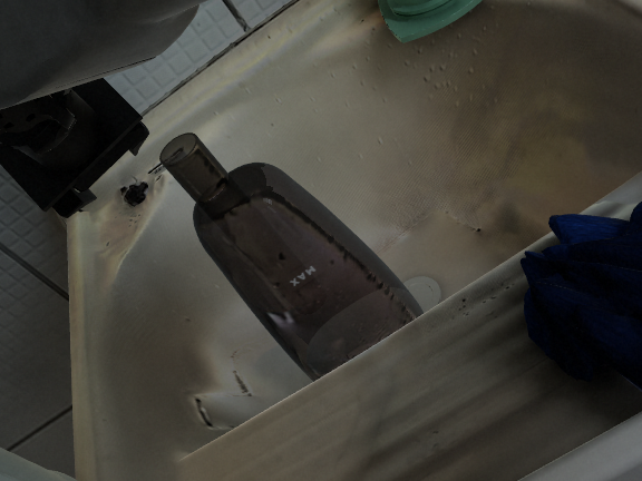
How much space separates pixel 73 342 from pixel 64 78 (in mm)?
323

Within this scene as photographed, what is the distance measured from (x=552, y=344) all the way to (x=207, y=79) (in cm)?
43.0

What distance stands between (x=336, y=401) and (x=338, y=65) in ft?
1.169

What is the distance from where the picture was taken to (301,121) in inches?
28.87

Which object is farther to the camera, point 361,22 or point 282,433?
point 361,22

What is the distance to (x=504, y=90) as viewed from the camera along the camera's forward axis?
2.114 ft

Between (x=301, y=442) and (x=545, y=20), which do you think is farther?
(x=545, y=20)

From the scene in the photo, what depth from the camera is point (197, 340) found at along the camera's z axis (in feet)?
2.153

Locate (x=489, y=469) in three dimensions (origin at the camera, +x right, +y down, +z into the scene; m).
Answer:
(0.090, 0.122, 0.385)

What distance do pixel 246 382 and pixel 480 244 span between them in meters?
0.259

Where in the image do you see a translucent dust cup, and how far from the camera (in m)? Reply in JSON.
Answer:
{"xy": [276, 251], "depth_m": 0.526}

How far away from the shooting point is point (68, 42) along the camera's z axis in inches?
11.45

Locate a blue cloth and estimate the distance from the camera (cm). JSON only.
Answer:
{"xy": [611, 274], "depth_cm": 38.9}

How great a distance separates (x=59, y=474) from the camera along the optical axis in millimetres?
425

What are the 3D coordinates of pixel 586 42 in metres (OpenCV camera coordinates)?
(0.200, -0.149, 0.548)

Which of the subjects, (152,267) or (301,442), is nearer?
(301,442)

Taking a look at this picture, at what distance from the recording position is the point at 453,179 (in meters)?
0.733

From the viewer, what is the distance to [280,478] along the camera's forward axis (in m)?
0.468

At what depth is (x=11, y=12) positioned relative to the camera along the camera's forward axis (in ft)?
0.968
